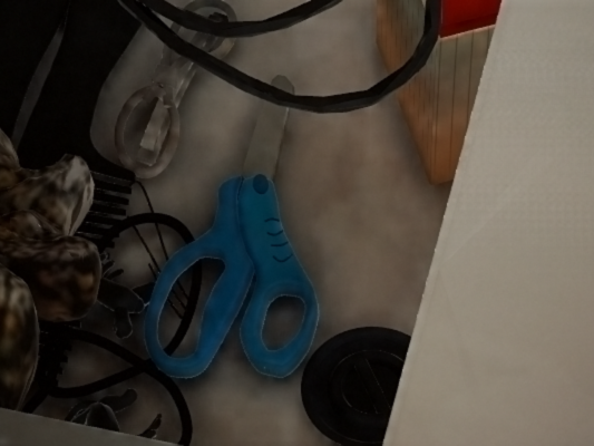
Measured from the camera, the hair tie at (175, 223) is 1063 millimeters away.
The camera depth at the spot at pixel (555, 223) is 759 millimeters.
The camera is separated from the blue scissors at (246, 226) by 1057 millimeters.
The spot at pixel (406, 45) sits 1054 millimeters from the camera.
The camera depth at the spot at pixel (388, 175) is 1078 millimeters.
The camera is separated from the spot at pixel (276, 126) by 1086 millimeters.
